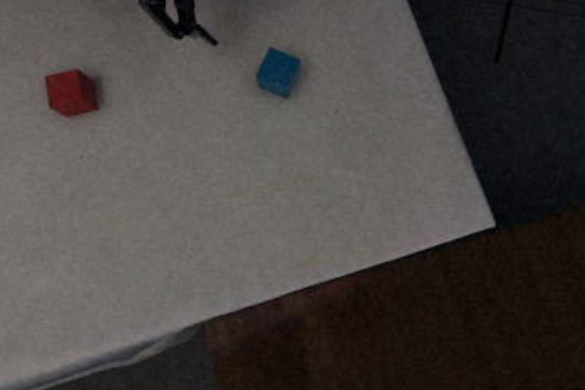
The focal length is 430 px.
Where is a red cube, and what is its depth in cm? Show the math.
Location: (72, 88)
Endpoints: (66, 71), (76, 115)
Apparent size = sqrt((76 - 66)^2 + (115 - 71)^2) = 45 px
Real size ≈ 6.7 cm
Depth = focal length * real size / apparent size = 430 * 6.7 / 45 = 64.0 cm
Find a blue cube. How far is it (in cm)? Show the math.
Location: (277, 64)
Endpoints: (269, 90), (287, 55)
Apparent size = sqrt((287 - 269)^2 + (90 - 55)^2) = 39 px
Real size ≈ 6.0 cm
Depth = focal length * real size / apparent size = 430 * 6.0 / 39 = 66.2 cm
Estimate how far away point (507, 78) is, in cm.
146.8
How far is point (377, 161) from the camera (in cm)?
64.5
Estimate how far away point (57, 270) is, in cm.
61.1
